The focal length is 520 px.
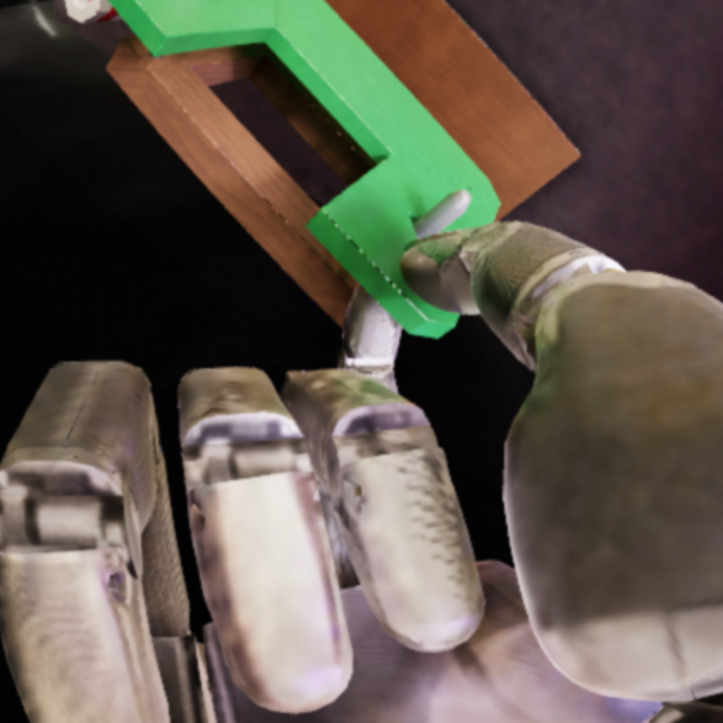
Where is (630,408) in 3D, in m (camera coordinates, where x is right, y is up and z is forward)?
(0.026, -0.005, 0.047)

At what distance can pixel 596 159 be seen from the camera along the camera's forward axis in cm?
25.0

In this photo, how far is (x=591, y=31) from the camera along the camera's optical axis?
0.694 feet

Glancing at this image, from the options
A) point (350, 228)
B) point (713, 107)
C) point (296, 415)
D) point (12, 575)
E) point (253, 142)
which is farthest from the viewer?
point (713, 107)

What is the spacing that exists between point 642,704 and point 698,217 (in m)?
0.277

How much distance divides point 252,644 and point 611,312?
0.187 feet

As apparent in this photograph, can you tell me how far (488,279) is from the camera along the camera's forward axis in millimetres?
91

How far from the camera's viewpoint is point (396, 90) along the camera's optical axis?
0.194 metres

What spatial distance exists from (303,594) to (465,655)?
3.4cm

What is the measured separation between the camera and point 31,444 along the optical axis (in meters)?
0.047

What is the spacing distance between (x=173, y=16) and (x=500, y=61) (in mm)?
186

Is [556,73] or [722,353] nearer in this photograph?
[722,353]

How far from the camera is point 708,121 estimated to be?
0.701ft

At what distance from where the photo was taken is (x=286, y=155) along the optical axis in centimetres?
31.5

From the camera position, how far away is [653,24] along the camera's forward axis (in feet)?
0.645

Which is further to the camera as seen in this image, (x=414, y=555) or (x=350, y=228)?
(x=350, y=228)

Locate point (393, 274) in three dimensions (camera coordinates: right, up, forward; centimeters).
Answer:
(0.8, 2.1, 12.6)

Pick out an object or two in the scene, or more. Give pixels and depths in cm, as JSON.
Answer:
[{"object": "green plate", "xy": [307, 40], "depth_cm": 15.9}]
